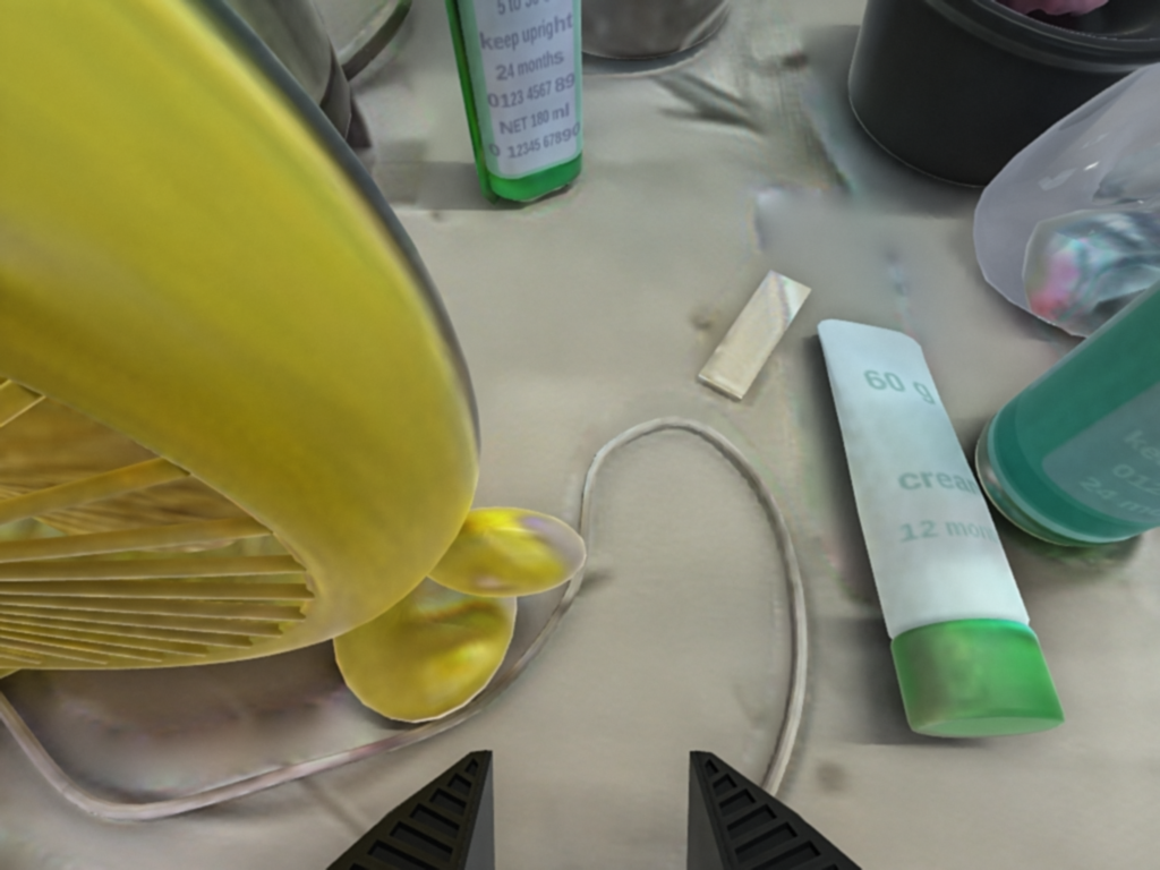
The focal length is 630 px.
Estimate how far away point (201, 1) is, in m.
0.051
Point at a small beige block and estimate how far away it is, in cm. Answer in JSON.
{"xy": [757, 326], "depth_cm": 22.6}
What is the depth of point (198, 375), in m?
0.055
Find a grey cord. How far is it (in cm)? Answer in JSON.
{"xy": [84, 803], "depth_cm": 16.1}
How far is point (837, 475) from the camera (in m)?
0.205
